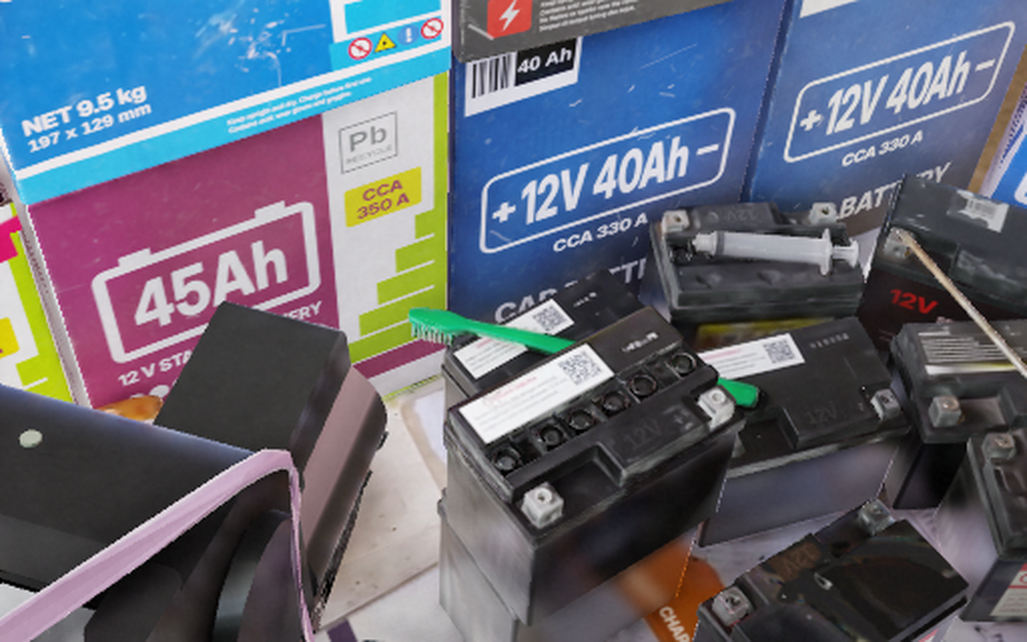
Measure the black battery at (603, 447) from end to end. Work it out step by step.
Actual size ≈ 13.7 cm
Opposite edges: (459, 536), (719, 376)
Size in the image = sqrt((719 - 459)^2 + (536 - 376)^2) = 305 px
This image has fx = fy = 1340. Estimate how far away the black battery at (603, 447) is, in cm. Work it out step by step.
Depth = focal length * actual size / size in the image = 1340 * 13.7 / 305 = 60.2 cm
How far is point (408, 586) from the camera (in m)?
0.725
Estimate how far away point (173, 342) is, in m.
0.676
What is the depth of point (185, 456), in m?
0.275
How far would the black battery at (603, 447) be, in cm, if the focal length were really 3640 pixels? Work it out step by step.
Depth = focal length * actual size / size in the image = 3640 * 13.7 / 305 = 163.5 cm
